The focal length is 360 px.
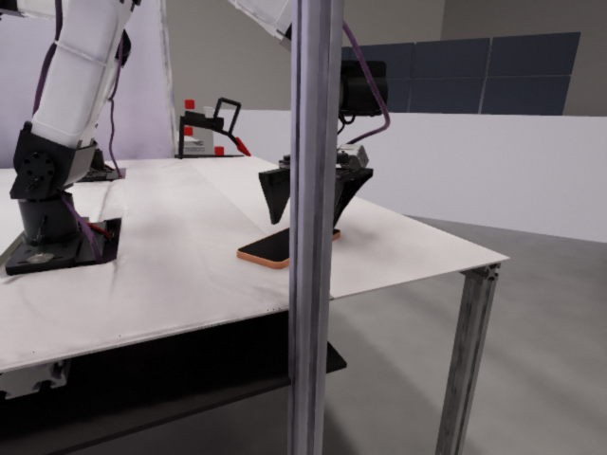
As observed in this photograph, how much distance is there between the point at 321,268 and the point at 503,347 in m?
1.569

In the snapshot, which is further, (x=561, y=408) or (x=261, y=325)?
(x=561, y=408)

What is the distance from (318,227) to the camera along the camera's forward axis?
321mm

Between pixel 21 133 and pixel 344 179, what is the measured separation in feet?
1.301

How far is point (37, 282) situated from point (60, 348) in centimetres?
14.9

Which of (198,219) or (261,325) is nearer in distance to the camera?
(261,325)

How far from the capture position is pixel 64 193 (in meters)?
0.499

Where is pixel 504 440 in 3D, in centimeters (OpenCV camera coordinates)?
(61.6, 65.4, 111.1)

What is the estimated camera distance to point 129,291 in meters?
0.381

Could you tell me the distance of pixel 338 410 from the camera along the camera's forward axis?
3.963 feet

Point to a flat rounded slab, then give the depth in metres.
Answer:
(268, 250), 0.471 metres

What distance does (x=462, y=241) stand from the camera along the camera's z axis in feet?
1.785

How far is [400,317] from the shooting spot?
5.821ft

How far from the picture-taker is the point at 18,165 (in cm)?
44.5

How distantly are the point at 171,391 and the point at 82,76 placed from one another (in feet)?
1.239

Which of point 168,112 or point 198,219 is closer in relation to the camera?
point 198,219

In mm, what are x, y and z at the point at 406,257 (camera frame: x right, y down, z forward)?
(137, 40, 481)

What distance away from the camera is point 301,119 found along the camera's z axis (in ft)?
0.932
